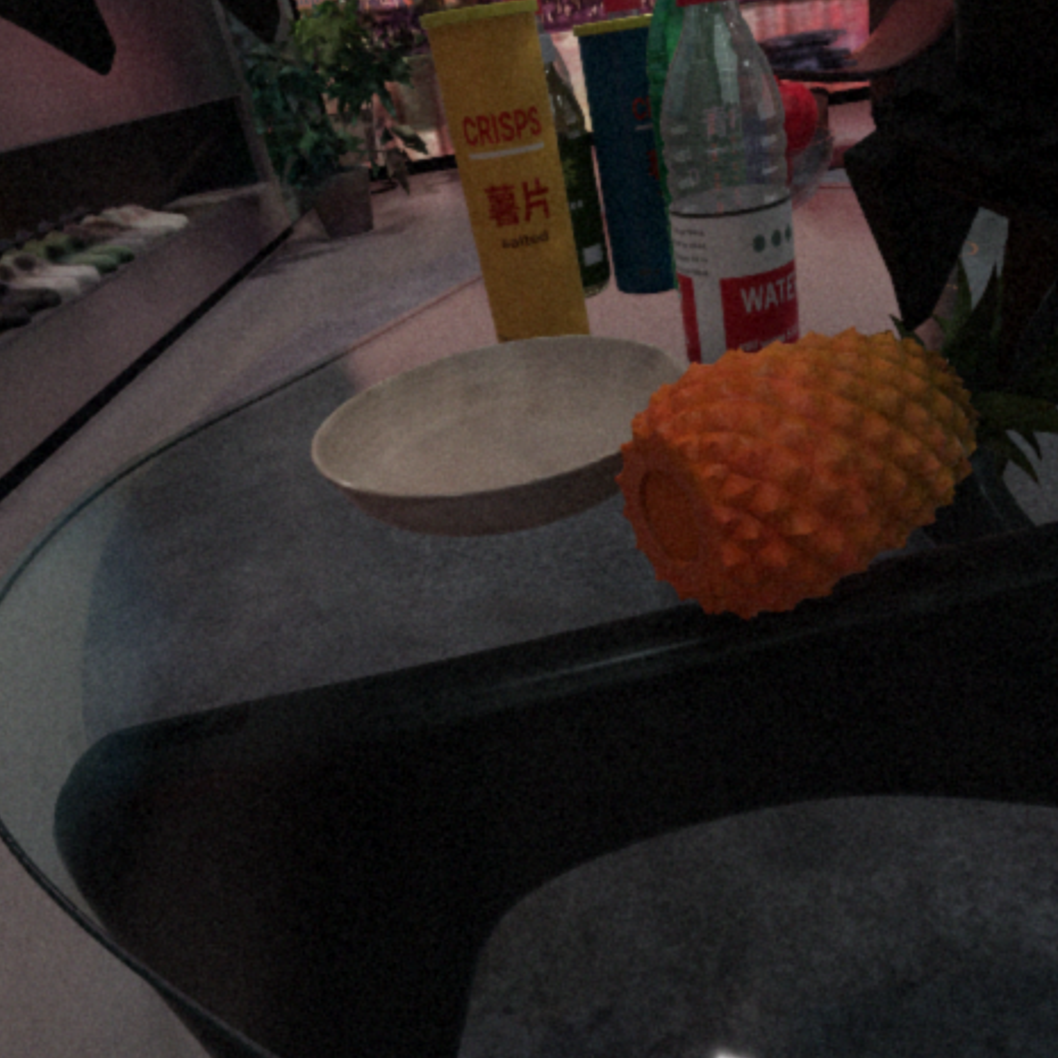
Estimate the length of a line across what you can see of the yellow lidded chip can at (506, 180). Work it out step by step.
Real size ~ 6.4 cm
Endpoints: (462, 189), (561, 171)
Size in the image = sqrt((561 - 462)**2 + (189 - 171)**2) = 101 px
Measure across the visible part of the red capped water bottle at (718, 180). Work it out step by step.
Real size ~ 5.8 cm
Endpoints: (669, 186), (787, 174)
Size in the image = sqrt((787 - 669)**2 + (186 - 174)**2) = 119 px
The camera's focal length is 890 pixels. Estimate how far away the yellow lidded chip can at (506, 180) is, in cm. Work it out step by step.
Depth = focal length * real size / size in the image = 890 * 6.4 / 101 = 56.4 cm
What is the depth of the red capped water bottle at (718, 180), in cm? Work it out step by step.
Depth = focal length * real size / size in the image = 890 * 5.8 / 119 = 43.4 cm
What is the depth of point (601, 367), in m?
0.52
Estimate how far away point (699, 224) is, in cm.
43.7
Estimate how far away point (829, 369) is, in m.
0.30
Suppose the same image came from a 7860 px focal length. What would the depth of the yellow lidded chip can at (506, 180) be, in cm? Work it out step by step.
Depth = focal length * real size / size in the image = 7860 * 6.4 / 101 = 498.1 cm
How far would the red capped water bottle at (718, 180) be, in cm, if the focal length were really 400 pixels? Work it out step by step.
Depth = focal length * real size / size in the image = 400 * 5.8 / 119 = 19.5 cm
